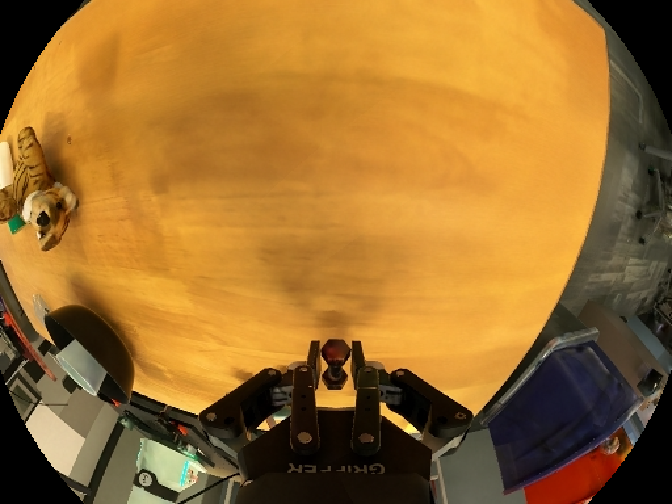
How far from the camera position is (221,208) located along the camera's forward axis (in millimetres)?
154

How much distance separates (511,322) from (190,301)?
0.32m

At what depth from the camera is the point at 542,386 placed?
1.927 feet

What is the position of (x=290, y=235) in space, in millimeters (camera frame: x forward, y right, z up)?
(163, -31, 11)

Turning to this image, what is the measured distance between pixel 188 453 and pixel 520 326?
65.7cm

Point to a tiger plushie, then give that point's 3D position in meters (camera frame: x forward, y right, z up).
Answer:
(59, 221), at (0.123, -0.262, 0.029)

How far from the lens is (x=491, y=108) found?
118 millimetres

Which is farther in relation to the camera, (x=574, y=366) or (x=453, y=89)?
(x=574, y=366)

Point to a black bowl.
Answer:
(74, 320)

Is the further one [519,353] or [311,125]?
[519,353]

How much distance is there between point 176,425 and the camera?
340 millimetres

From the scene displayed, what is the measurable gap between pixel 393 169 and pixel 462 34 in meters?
0.11

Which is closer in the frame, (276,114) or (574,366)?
(276,114)

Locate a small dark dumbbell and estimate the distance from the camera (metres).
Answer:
(336,357), 0.165 metres

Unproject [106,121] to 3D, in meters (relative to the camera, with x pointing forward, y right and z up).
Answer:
(0.117, -0.189, 0.108)

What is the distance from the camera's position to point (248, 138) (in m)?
0.13

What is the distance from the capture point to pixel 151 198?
150 millimetres

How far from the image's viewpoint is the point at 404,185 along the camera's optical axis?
14.6 cm

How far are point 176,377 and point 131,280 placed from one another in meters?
0.17

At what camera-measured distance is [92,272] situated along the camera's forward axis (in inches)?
7.34
